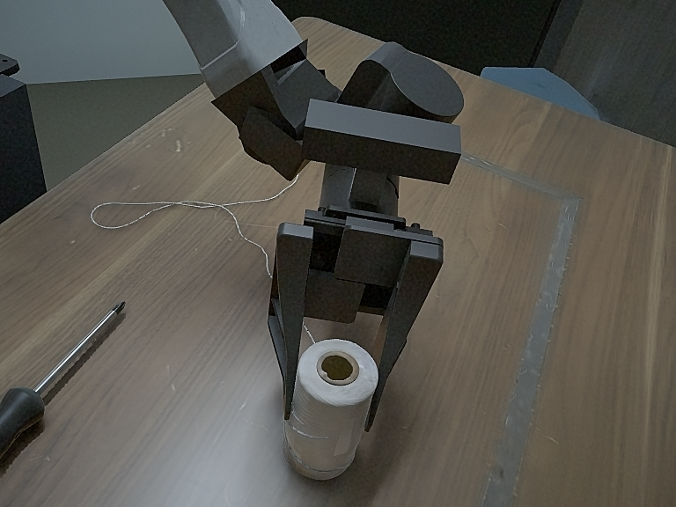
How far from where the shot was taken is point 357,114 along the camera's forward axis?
1.200ft

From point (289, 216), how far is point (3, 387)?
0.956 feet

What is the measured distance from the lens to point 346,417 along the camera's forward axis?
37.6 cm

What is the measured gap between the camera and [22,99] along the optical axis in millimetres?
726

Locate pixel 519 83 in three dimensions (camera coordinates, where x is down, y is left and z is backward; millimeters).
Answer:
(-486, -519, -1803)

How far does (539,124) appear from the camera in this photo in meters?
0.84

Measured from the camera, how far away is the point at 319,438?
38.9 cm

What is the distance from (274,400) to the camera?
1.553 feet

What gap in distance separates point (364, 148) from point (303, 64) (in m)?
0.14

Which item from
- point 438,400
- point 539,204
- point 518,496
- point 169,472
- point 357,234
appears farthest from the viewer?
point 539,204

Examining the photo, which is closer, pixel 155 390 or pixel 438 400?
pixel 155 390

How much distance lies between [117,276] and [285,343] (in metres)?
0.21

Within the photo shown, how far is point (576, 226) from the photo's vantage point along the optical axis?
0.69 meters

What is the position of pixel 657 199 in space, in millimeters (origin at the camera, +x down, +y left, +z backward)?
(-65, -385, -760)

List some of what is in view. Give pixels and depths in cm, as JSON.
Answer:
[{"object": "screwdriver", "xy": [23, 404], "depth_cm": 41.0}, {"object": "white spool", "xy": [316, 417], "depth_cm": 37.8}]

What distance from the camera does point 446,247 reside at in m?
0.63

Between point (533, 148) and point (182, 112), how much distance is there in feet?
1.42

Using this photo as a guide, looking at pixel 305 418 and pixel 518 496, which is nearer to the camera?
pixel 305 418
